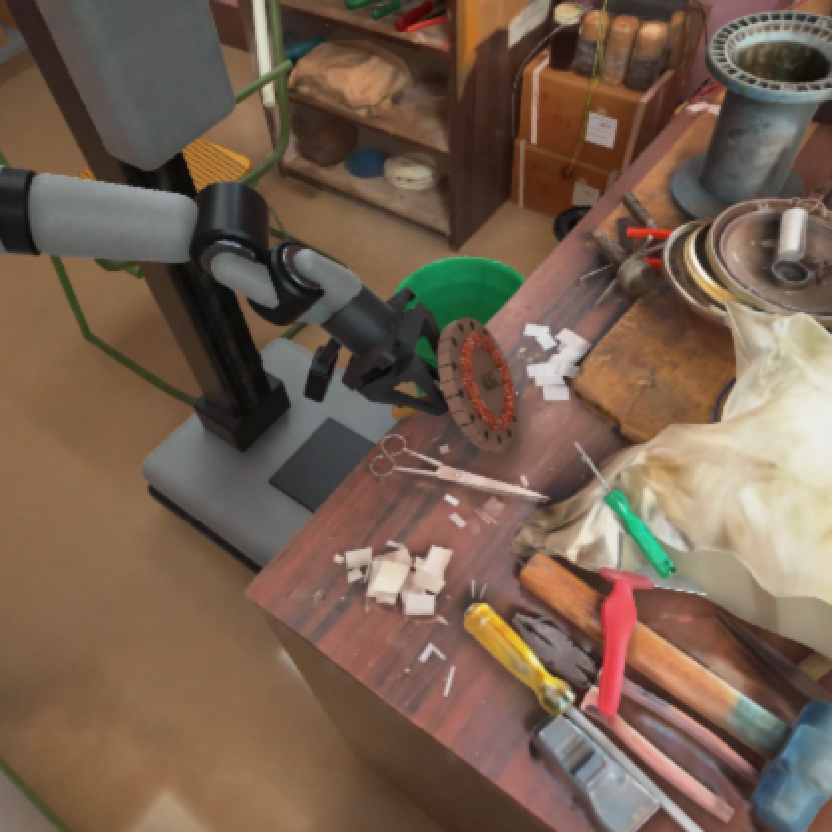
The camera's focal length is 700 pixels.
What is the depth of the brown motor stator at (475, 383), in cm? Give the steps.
Physical span ≈ 13.1 cm
Opposite edges: (447, 326), (507, 445)
Span in pixels = sqrt((507 - 447)^2 + (445 - 326)^2) = 133 px
Depth = focal length * physical span / span in pixels = 700 * 13.1 / 133 = 68.9 cm
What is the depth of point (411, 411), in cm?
72.9
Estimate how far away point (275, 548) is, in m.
1.358
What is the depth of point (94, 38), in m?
0.726
